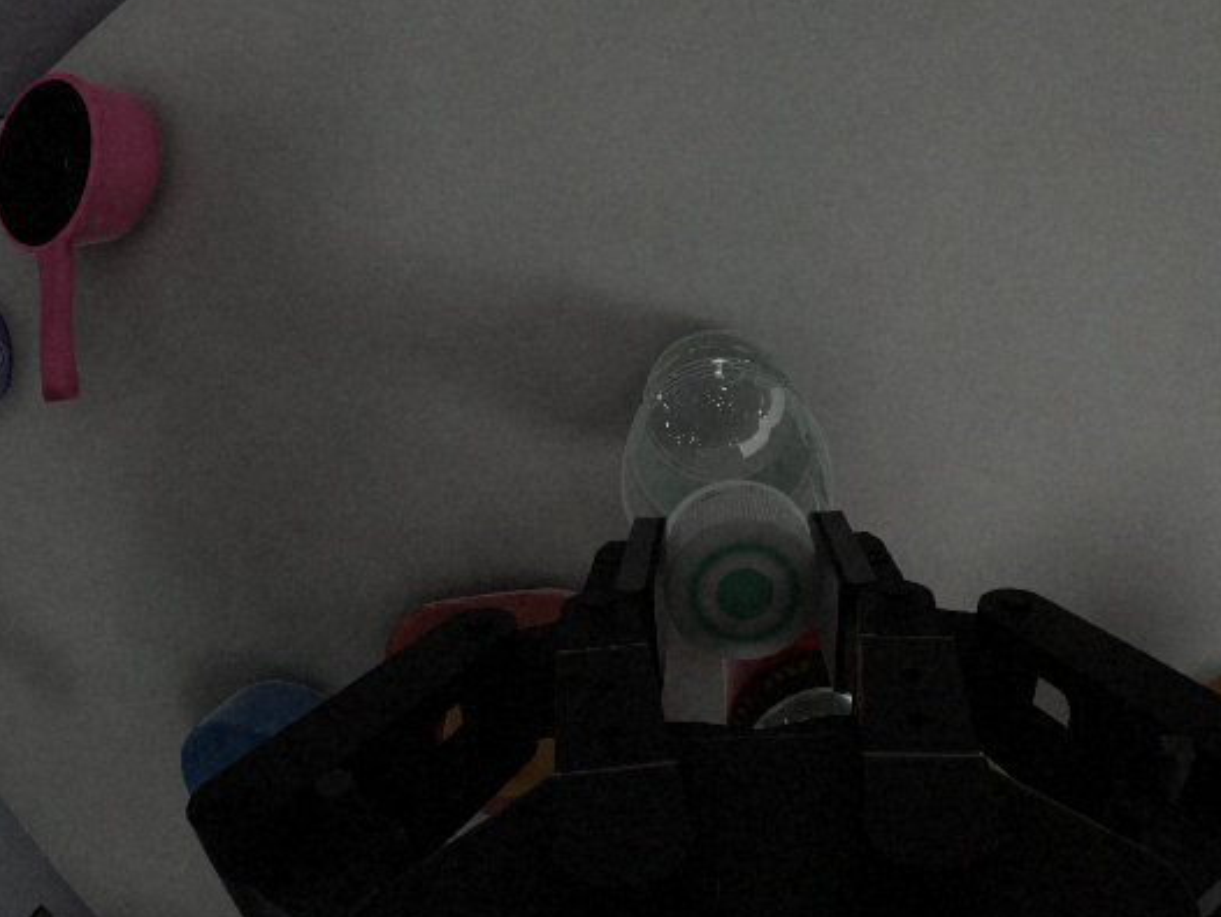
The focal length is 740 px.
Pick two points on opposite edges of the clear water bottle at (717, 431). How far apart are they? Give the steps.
Real span ≈ 4.9 cm
Edge pixels: (629, 434), (818, 428)
Apparent span = √((818 − 629)² + (434 − 428)²) = 189 px
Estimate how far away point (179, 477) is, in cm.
32.7
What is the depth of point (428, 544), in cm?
33.8
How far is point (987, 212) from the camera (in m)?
0.297
